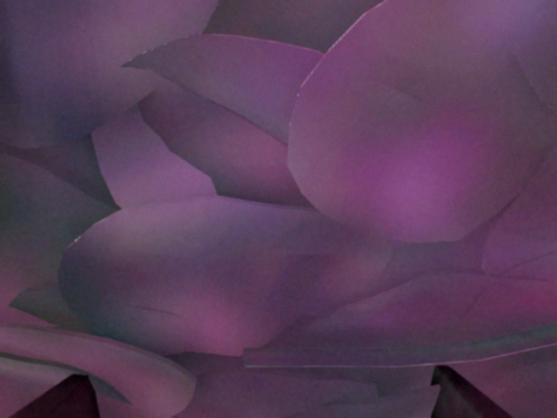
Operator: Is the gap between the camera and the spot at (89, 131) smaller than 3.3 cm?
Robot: No
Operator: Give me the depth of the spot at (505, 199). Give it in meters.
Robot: Around 0.075 m
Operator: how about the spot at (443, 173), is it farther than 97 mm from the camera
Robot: No
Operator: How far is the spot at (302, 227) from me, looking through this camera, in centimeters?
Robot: Around 8.6 cm
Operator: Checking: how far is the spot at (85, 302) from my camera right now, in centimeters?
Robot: Around 8.9 cm
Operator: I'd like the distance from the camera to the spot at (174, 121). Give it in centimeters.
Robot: Around 7.6 cm
